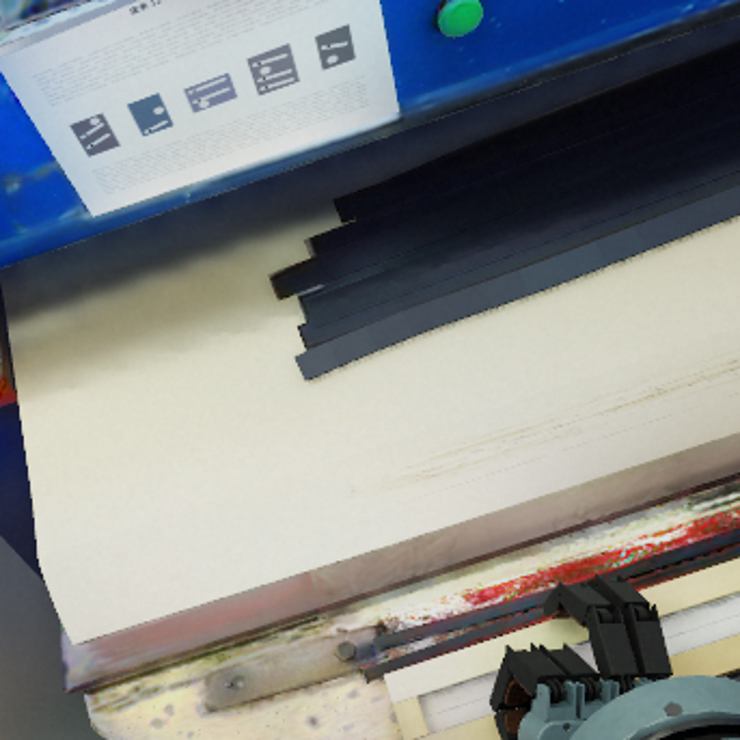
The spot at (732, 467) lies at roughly 1051 millimeters from the camera.
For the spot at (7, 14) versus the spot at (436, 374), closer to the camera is the spot at (7, 14).
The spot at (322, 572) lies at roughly 1053 millimeters from the camera.
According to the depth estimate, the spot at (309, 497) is 1090 millimeters from the camera.
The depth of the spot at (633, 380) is 1103 millimeters.
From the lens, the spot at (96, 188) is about 1097 millimeters away.
